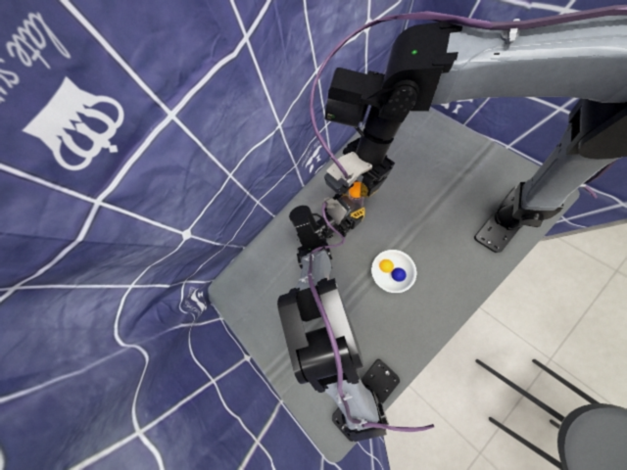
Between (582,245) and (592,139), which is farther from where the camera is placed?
(582,245)

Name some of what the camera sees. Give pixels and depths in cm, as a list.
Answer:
- stool (594, 424): 62.5 cm
- white bowl (384, 282): 56.1 cm

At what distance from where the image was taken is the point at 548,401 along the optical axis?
1.00 metres

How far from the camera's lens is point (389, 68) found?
24.4 cm

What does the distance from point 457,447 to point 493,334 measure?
61.0 cm

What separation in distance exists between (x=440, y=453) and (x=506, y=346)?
66.1 centimetres

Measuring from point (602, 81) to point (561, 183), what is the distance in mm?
209

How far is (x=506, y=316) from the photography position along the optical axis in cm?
110.6

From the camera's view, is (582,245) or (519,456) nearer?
(519,456)

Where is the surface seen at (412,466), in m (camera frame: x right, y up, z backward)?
(0.521, -1.215, -1.039)

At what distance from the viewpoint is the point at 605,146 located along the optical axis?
0.773ft

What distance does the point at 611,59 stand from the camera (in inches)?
7.06

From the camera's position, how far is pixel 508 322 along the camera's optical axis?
3.601 ft

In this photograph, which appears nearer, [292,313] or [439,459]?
[292,313]

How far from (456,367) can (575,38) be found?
140.5 cm

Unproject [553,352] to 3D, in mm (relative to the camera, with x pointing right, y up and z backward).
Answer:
(1251, -616, -1035)

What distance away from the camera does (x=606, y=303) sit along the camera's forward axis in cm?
103.9

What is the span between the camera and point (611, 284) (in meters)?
1.05
